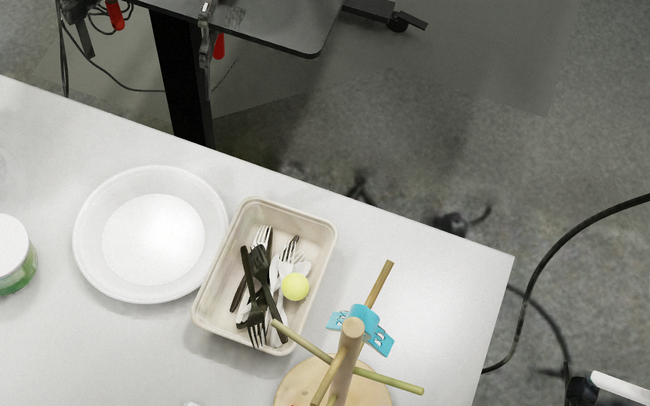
By my estimate, the blue clothes peg located at [369, 314] is 0.869 m from the camera.
By my estimate, point [117, 202] is 1.272 m from the camera.
By my estimate, point [304, 376] is 1.154 m from the camera.
By my estimate, the yellow ball located at [294, 285] is 1.177 m from the camera.
By my estimate, the black plastic fork located at [258, 317] is 1.154 m from the camera.
By my estimate, the white plate located at [139, 208] is 1.275 m from the camera.
